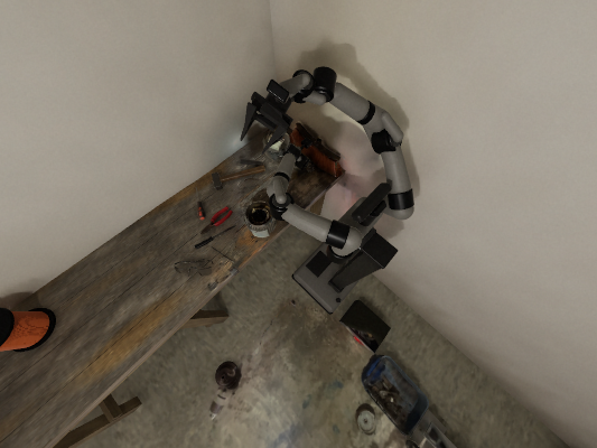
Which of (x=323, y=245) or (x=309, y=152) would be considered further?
(x=323, y=245)

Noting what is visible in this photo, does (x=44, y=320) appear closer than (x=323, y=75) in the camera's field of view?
No

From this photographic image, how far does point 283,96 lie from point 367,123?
0.323 metres

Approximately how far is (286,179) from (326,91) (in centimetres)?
34.0

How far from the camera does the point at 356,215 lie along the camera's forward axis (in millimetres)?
655

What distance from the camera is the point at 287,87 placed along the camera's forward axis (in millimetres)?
489

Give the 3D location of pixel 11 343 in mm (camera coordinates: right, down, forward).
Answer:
(-1018, 425, 825)

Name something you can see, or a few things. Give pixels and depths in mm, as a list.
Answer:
- ribbed metal cylinder [264, 208]: 1036 mm
- copper reel [30, 325]: 869 mm
- hammer [217, 179]: 1179 mm
- dark round container [226, 379]: 1678 mm

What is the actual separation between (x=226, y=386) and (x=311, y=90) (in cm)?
208.0

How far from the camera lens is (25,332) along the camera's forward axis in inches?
33.53

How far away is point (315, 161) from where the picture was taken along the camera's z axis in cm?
121.2

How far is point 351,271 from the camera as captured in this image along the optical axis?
120.2 centimetres

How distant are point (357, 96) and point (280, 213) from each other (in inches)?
16.25

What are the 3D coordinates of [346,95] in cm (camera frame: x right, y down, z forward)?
(13.2, -34.2, 55.3)

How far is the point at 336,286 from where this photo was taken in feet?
5.688

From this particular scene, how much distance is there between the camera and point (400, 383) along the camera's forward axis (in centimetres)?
166.2

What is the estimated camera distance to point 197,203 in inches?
44.58

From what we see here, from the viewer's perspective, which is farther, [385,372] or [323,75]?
[385,372]
